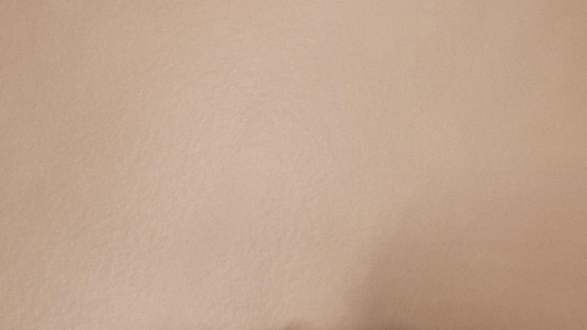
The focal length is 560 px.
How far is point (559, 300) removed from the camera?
0.455 feet

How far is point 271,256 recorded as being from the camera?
0.476 ft

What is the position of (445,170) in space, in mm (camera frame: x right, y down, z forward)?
(40, 1, 146)

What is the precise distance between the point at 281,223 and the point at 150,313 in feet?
0.131

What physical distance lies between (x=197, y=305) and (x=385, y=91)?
0.243ft

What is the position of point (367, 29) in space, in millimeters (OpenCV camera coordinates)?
(20, -37, 153)

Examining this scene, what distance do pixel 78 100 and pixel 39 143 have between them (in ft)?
0.049

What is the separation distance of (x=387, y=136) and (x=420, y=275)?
0.122 ft

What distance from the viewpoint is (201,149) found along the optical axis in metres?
0.151

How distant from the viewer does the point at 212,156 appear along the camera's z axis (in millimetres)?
150

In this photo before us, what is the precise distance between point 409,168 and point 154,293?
7.3cm

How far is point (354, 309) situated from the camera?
0.465 feet

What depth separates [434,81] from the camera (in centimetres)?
15.0

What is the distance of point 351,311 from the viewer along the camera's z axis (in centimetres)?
14.2

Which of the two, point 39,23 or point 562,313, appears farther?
point 39,23

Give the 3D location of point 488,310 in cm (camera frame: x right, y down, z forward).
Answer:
(5.0, 3.7, 13.9)

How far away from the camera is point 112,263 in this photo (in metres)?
0.147

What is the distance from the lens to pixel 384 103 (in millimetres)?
150
